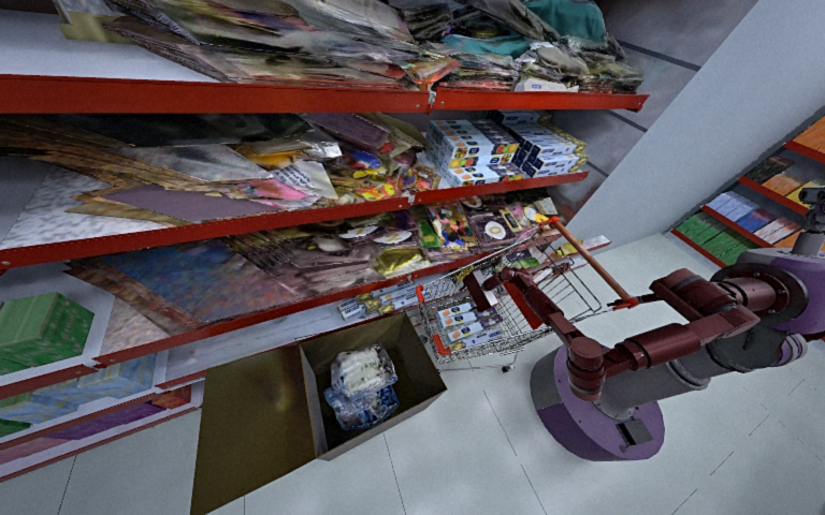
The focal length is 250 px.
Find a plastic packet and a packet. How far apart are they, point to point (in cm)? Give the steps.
Plastic packet: pixel (371, 271), depth ≈ 100.1 cm
Packet: pixel (197, 277), depth ≈ 83.3 cm
Gap across the image ≈ 55.1 cm
Depth gap = 100.1 - 83.3 = 16.8 cm
Distance = √(gap across the image² + depth gap²) = √(55.1² + 16.8²) = 57.6 cm
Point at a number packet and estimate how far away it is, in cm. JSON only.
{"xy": [492, 232], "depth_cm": 123.2}
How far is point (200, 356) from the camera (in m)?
1.048
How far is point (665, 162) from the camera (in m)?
1.496
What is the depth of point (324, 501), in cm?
109.5
